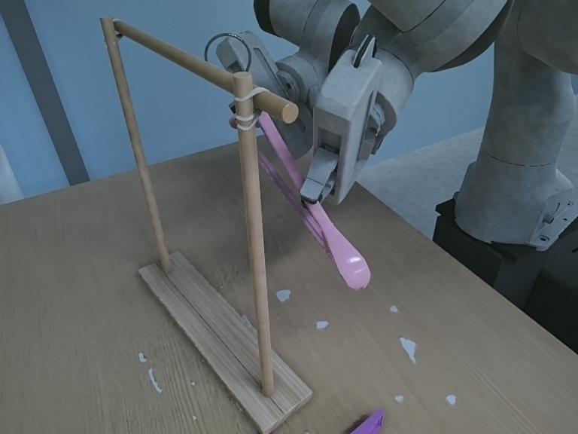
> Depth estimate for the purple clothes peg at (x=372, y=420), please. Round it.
It's roughly 0.44 m from the lens.
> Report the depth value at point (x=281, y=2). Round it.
0.66 m from the camera.
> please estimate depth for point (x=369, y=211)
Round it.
0.79 m, roughly.
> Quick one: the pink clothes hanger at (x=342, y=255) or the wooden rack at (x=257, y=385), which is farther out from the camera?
The wooden rack, it's more distant.
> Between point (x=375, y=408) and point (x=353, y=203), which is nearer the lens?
Should be point (x=375, y=408).
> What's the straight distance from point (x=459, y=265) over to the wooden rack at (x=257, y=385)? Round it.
They're about 0.37 m apart.
